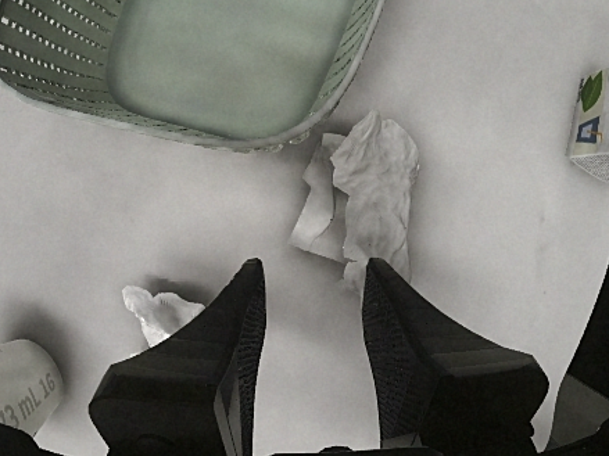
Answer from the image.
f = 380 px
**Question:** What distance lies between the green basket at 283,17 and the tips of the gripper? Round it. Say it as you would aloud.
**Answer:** Six inches

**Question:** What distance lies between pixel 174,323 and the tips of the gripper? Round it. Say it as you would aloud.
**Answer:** Three inches

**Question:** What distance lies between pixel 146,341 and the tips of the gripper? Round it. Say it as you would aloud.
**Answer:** Five inches

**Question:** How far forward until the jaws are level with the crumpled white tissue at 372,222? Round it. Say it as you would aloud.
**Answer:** Two inches

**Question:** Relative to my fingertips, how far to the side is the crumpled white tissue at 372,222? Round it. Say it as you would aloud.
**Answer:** One inch to the right

